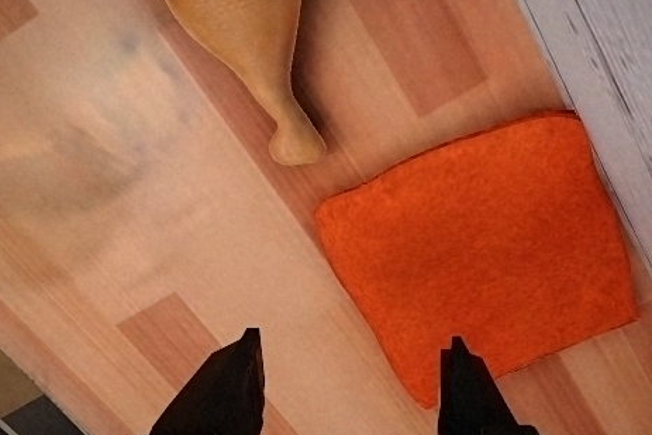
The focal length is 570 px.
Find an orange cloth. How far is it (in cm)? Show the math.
Pixel: (452, 254)
Edges: (359, 309), (611, 201)
Apparent size = √((611 − 359)² + (309 − 201)²) = 274 px
True size ≈ 10.5 cm
Depth = focal length × true size ÷ apparent size = 570 × 10.5 ÷ 274 = 21.8 cm
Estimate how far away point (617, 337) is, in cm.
24.5
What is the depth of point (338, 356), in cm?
24.3
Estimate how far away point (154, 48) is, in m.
0.20
